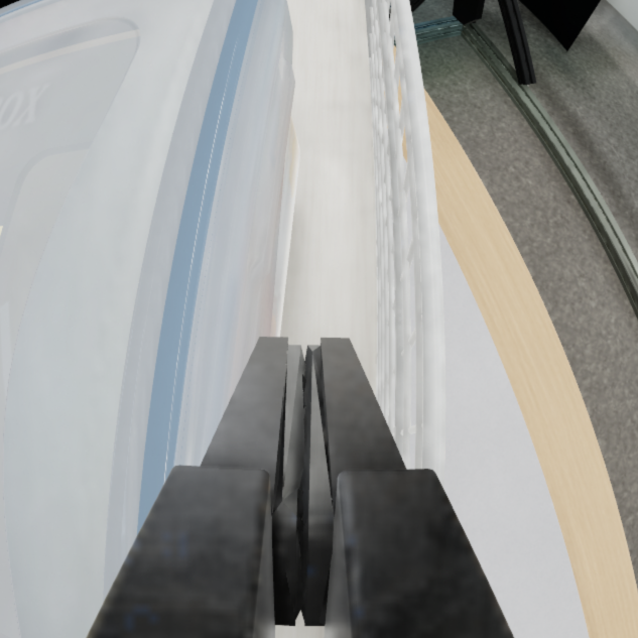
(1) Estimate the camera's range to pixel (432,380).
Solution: 9.2 centimetres
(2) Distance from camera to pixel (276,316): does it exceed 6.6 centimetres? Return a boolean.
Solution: true
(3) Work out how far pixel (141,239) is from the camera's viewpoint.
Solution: 6.1 centimetres
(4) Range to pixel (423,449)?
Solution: 9.0 centimetres
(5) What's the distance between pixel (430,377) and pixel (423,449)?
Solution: 1.4 centimetres
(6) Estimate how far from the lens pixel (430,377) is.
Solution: 9.2 centimetres
